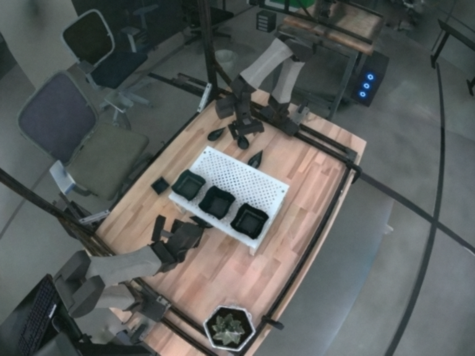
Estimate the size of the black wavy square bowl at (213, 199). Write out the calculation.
Real size ≈ 8.3 cm
Edges: (209, 214), (224, 190)
Apparent size = √((224 - 209)² + (214 - 190)²) = 28 px
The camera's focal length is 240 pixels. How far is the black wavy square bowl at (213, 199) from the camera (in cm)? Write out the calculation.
Depth = focal length · real size / apparent size = 240 · 8.3 / 28 = 71.1 cm
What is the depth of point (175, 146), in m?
1.019
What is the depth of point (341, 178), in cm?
90.6
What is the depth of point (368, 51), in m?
1.433
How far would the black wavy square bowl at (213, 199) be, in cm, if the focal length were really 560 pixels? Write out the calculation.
Depth = focal length · real size / apparent size = 560 · 8.3 / 28 = 166.0 cm
